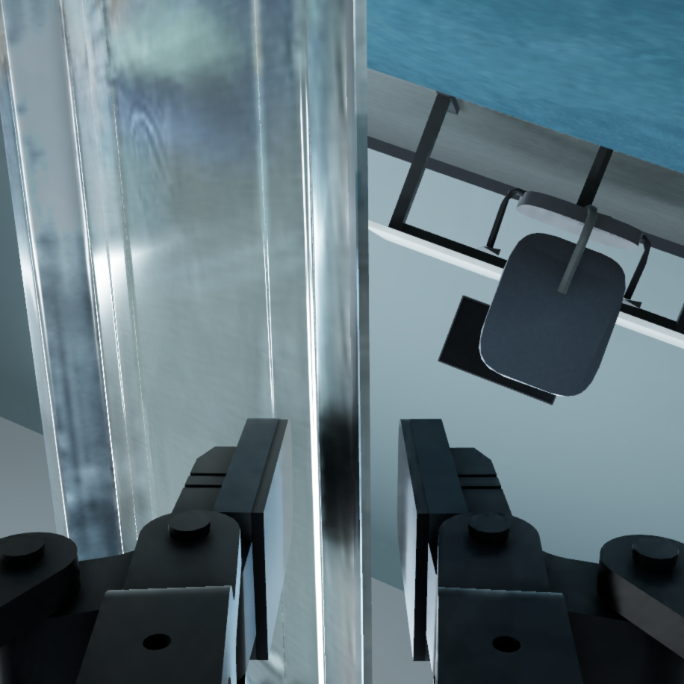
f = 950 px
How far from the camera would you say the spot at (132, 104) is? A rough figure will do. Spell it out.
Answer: Twenty-three centimetres
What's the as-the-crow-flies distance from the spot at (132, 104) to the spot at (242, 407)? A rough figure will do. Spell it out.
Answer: Eight centimetres
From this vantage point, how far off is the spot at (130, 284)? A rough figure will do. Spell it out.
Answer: Twenty-five centimetres
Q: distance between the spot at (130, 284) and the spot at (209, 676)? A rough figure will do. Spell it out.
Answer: Eighteen centimetres
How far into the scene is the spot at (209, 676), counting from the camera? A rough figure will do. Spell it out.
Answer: Eight centimetres
